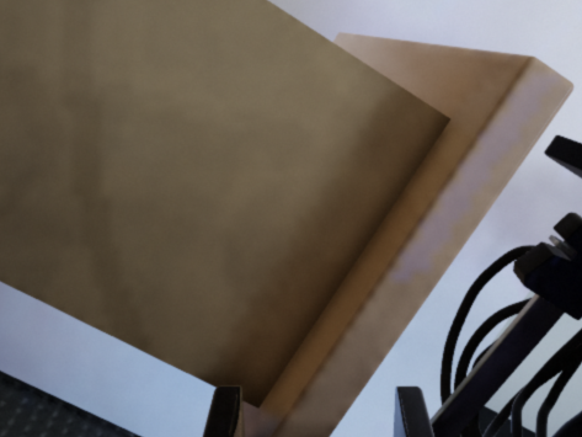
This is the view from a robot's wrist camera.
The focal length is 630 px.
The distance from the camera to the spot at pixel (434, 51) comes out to 20.6 cm.
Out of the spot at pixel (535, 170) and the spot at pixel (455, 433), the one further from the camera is the spot at pixel (535, 170).
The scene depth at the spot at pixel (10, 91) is 15.2 cm.
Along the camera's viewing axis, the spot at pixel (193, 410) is 104.7 cm out.
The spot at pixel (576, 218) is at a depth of 31.5 cm.
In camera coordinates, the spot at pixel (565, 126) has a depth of 92.7 cm.
